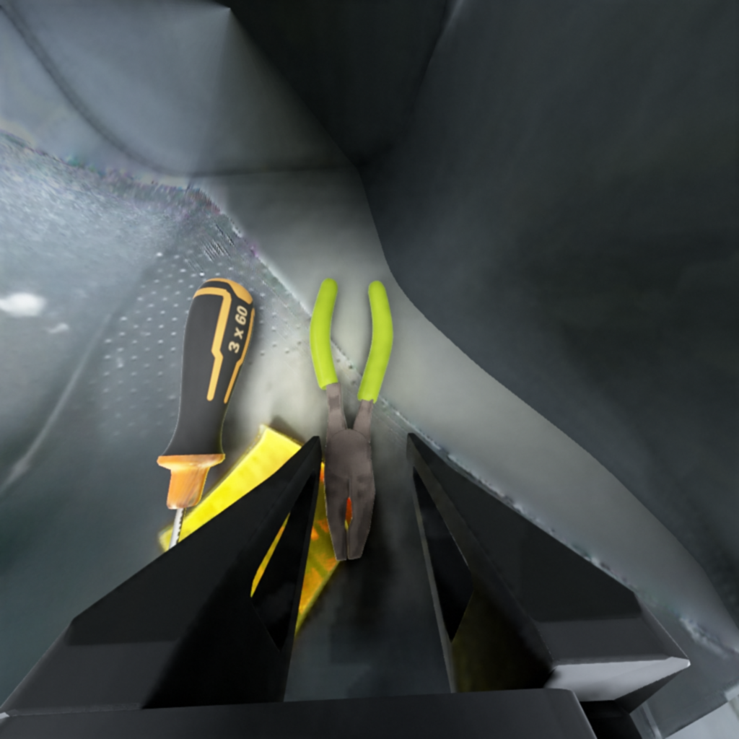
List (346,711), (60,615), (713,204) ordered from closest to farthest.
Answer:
(346,711), (713,204), (60,615)

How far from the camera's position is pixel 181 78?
15.2 cm

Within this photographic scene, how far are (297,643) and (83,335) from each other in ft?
0.662

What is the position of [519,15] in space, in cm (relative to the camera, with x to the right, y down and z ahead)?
(6.2, -14.5, 9.0)

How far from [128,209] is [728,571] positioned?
1.253 feet

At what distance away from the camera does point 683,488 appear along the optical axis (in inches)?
3.73

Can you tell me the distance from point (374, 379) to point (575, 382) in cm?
11.1

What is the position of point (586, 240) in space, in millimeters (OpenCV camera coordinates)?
(91, -54, 92)

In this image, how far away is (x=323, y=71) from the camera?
15.8 cm

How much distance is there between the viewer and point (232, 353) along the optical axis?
0.117 metres

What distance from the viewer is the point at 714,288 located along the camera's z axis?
7.1 centimetres

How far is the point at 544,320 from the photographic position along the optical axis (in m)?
0.122

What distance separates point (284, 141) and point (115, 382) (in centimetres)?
22.1

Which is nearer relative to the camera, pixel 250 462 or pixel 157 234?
pixel 250 462

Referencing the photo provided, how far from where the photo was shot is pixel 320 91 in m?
0.164

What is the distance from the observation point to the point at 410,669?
0.265 feet

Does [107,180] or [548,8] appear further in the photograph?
[107,180]

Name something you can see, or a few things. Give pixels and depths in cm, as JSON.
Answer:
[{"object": "green handled pliers", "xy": [343, 451], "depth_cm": 10.9}]
